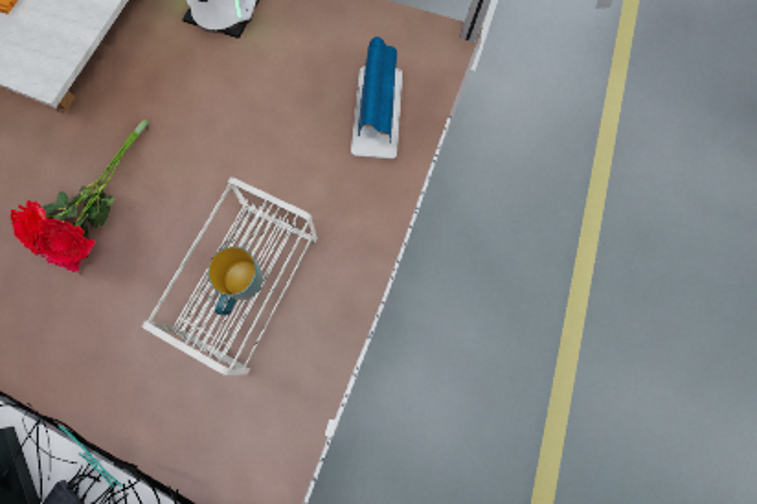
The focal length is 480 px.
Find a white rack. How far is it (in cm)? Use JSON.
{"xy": [239, 370], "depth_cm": 87.2}
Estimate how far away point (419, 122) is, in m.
1.12
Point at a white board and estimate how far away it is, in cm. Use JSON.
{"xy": [67, 15], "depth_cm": 121.4}
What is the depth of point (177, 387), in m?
0.96
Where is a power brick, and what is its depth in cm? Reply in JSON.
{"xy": [0, 492], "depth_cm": 88.9}
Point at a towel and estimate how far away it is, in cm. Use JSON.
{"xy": [372, 107], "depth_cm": 100.3}
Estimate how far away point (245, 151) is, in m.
1.13
